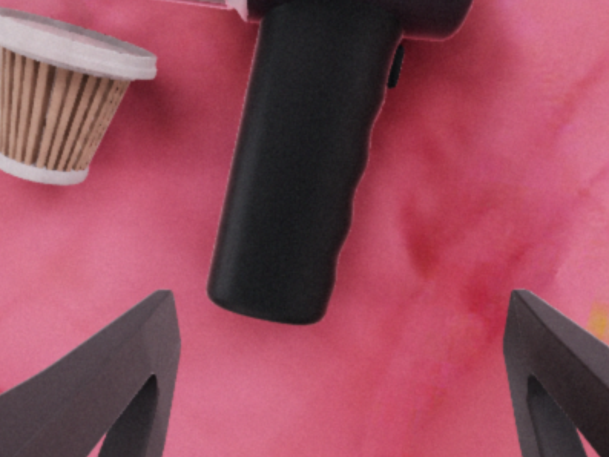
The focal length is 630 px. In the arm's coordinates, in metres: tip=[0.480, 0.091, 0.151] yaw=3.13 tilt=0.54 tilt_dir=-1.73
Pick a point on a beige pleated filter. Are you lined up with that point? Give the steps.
Beige pleated filter: pixel (74, 78)
Where the gripper would land: (319, 267)
Offset right in the picture: about -0.070 m
Offset up in the picture: about 0.054 m
Picture right, in the arm's axes = (cos(yaw), sin(yaw)) = (cos(3.13), sin(3.13)) = (-1.000, 0.012)
Picture up, in the arm's axes = (-sin(yaw), cos(yaw)) = (-0.012, -1.000)
Move = offset right * picture right + offset up * picture up = -0.070 * (-1.000, 0.012) + 0.054 * (-0.012, -1.000) = (0.069, -0.055) m
Goal = tip + move = (0.480, 0.091) + (0.069, -0.055) = (0.549, 0.036) m
Length of the move = sqrt(0.069^2 + (-0.055)^2) = 0.088 m
Lined up (within 0.02 m)? 0.088 >= 0.02, so no
